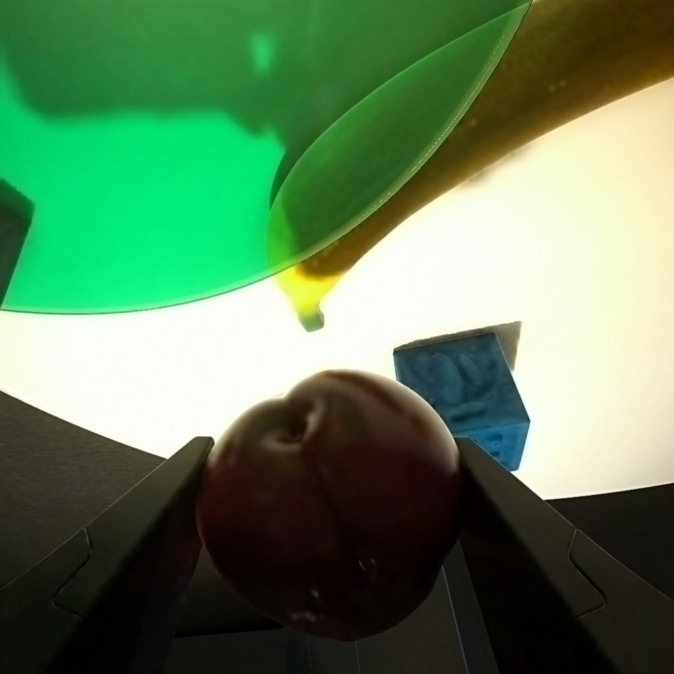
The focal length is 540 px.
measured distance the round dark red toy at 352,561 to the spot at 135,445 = 27 cm
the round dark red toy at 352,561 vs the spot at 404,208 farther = the spot at 404,208
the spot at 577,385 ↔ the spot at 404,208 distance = 22 cm
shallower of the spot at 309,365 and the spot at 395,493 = the spot at 395,493
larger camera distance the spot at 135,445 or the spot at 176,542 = the spot at 135,445
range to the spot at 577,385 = 33 cm
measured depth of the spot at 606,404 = 36 cm
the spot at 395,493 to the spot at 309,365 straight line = 20 cm
